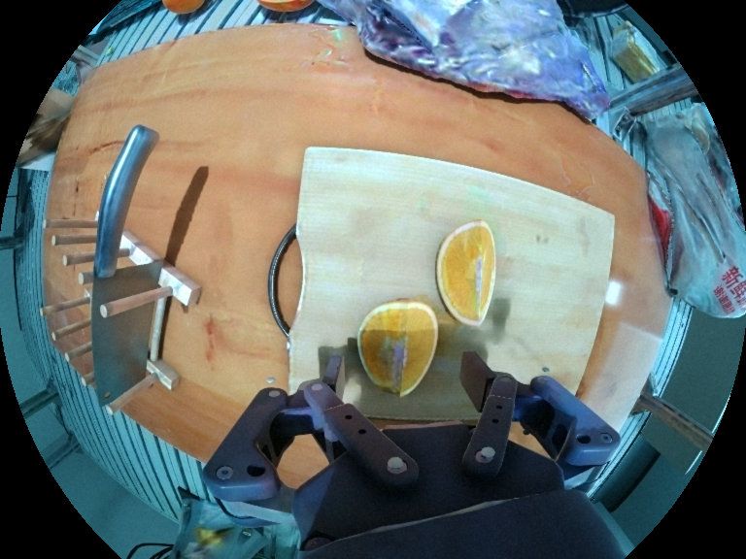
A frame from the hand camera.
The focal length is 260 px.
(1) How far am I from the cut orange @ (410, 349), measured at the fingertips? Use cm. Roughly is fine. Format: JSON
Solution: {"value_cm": 2}
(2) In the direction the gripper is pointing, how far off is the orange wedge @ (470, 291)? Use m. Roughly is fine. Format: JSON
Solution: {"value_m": 0.02}
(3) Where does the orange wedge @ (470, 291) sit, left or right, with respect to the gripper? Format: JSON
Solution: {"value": "right"}
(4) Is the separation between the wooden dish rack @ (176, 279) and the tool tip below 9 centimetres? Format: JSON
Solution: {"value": false}
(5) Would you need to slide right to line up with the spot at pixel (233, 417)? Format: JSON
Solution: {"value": false}
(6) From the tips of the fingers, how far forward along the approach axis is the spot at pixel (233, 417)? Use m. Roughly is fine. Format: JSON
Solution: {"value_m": 0.07}
